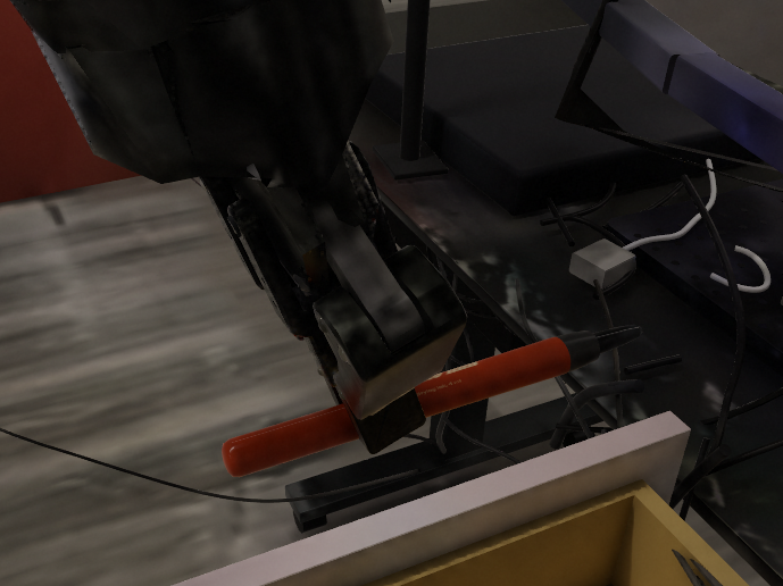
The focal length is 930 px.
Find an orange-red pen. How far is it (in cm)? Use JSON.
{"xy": [551, 353], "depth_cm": 31.9}
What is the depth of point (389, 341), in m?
0.197
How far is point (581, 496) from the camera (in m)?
0.545
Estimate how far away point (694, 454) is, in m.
0.636
